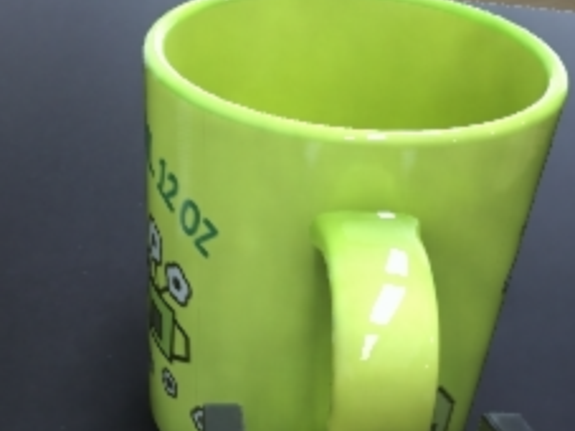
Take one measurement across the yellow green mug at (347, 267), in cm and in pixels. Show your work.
Real span ≈ 7.8 cm
Edges: (147, 267), (513, 267)
Span in pixels = 513 - 147 = 366 px
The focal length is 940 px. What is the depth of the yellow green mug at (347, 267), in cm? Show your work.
Distance from the camera = focal length · real span / span in pixels = 940 · 7.8 / 366 = 20.0 cm
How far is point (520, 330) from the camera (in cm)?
28.3
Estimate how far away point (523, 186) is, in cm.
18.1
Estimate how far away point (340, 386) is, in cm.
15.3
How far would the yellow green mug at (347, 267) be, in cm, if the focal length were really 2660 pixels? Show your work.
Distance from the camera = focal length · real span / span in pixels = 2660 · 7.8 / 366 = 56.7 cm
